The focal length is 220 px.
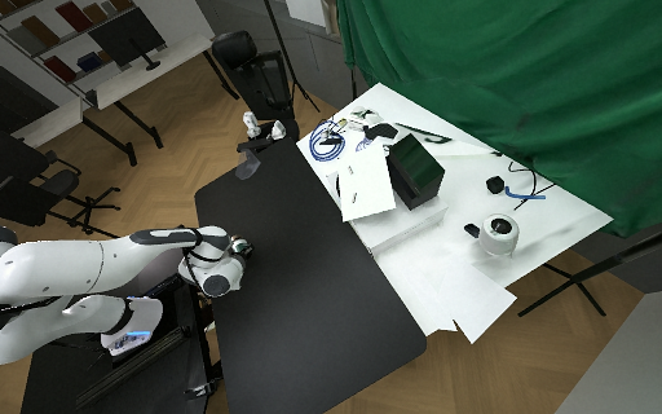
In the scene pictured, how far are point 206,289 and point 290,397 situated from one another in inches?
18.13

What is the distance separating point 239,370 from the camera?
2.597 ft

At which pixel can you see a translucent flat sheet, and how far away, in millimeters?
(251, 162), 1345 millimeters

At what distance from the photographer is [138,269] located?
0.511 meters

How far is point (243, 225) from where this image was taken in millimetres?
1123

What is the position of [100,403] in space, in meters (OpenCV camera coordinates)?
(-0.873, 0.741, 0.823)

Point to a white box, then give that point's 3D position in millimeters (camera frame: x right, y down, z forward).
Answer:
(407, 223), at (297, 62, 840)

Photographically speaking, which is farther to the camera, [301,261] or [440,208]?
[301,261]

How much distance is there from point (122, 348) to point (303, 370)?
705 millimetres

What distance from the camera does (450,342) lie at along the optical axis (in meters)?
1.291

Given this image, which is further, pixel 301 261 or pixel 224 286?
pixel 301 261

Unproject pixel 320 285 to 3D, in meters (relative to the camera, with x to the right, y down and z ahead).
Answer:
(-0.045, 0.317, 0.883)

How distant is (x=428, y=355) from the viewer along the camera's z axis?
1.283m

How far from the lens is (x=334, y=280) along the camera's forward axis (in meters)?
0.881

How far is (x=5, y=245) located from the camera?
0.409 meters

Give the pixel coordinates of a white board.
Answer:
(366, 172)

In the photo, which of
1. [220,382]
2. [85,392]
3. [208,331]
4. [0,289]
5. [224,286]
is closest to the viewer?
[0,289]

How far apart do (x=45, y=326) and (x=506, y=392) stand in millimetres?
1884

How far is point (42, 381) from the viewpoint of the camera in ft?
3.015

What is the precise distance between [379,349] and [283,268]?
1.577ft
